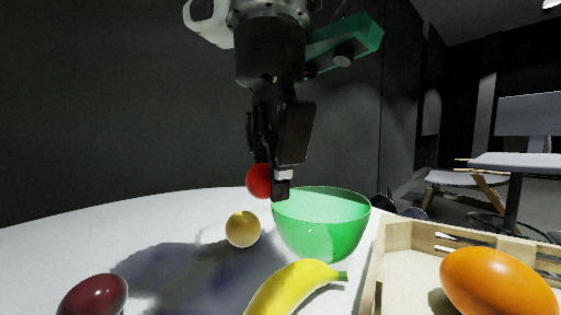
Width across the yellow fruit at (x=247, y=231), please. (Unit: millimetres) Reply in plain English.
That'd be about 57 mm.

